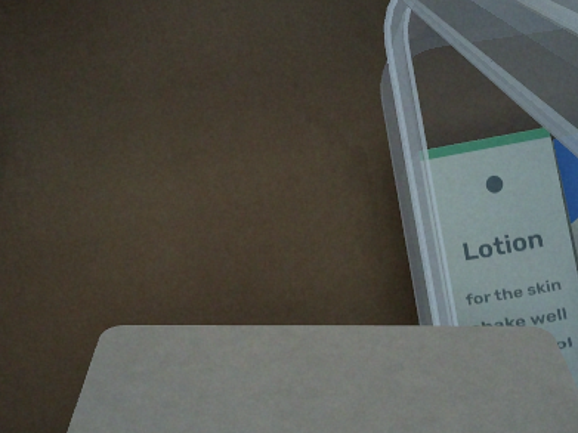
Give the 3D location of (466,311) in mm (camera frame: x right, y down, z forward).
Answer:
(38, 20, 185)

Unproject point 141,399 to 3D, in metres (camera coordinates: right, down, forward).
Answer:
(-0.021, 0.026, 0.125)

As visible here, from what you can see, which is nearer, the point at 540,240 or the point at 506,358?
the point at 506,358

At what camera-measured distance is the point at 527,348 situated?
136 mm

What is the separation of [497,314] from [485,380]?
5.8 cm

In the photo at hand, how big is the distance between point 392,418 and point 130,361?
0.041 meters

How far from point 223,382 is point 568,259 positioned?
0.091 metres

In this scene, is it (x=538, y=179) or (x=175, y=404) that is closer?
(x=175, y=404)

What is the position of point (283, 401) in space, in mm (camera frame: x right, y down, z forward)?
(-1, 26, 125)

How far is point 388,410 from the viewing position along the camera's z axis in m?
0.123

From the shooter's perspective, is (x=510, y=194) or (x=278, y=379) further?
(x=510, y=194)

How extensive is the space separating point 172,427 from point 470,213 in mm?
92

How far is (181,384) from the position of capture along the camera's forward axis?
5.05 inches

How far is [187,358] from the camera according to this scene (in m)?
0.134

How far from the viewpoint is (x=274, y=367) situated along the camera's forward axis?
5.19 inches

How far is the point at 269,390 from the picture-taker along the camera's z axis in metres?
0.127

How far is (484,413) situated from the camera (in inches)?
4.83

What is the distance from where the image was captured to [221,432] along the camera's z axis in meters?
0.119

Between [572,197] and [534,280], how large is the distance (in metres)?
0.021

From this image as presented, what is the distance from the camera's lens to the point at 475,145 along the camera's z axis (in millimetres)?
190

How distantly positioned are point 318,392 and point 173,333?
0.027 meters
